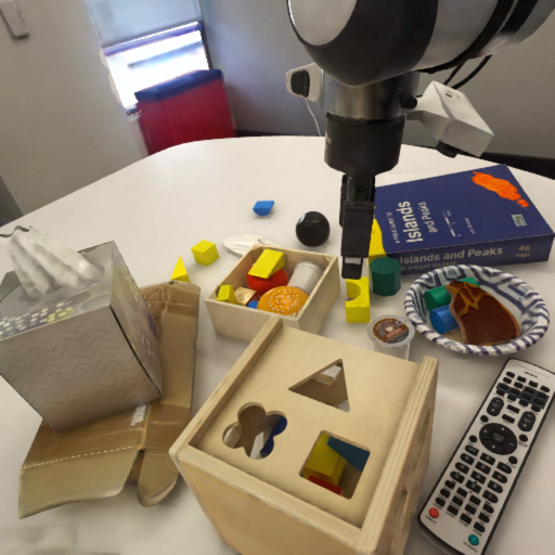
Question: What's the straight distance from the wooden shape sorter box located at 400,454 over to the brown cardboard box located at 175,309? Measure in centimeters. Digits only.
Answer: 36.6

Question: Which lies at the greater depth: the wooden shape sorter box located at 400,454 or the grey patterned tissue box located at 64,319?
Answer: grey patterned tissue box

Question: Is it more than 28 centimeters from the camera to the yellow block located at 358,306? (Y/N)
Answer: Y

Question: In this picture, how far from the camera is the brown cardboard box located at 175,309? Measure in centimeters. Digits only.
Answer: 54.4

